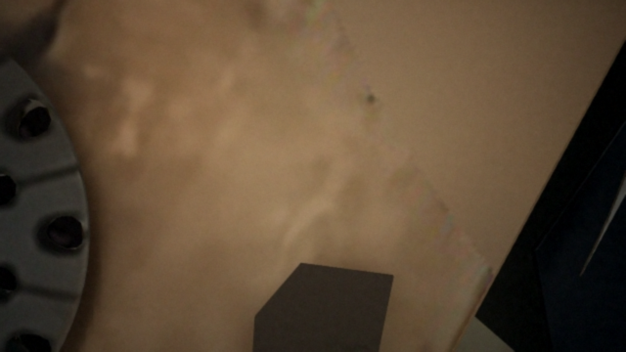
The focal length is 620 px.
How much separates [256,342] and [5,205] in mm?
75

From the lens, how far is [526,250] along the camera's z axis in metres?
0.392

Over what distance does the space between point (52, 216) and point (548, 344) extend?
1.062 ft

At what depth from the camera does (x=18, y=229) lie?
6.22 inches

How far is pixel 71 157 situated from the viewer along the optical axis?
0.530 ft

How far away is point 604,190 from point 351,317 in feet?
0.893

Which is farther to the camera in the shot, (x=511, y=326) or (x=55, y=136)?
(x=511, y=326)

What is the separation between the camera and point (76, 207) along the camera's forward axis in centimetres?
16.2

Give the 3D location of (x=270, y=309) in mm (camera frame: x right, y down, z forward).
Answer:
(-12, 37, 171)

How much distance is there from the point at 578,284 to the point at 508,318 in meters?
0.095

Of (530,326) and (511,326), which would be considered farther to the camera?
(511,326)

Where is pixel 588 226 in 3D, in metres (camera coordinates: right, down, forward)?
(0.170, 0.031, 0.381)

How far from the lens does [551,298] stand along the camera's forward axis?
0.381 m

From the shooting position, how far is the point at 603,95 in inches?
17.46

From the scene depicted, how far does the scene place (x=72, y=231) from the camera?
17.4cm

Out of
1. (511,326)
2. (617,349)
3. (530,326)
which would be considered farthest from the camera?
(511,326)

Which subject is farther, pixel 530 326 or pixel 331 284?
pixel 530 326

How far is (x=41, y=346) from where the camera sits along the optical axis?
0.174m

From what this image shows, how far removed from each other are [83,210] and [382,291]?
8.3cm

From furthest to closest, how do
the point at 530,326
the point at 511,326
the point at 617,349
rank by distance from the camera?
the point at 511,326 → the point at 530,326 → the point at 617,349

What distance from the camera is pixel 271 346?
0.171 meters

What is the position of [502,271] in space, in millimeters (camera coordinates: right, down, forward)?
(141, 71, 458)

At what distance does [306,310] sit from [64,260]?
0.066 m
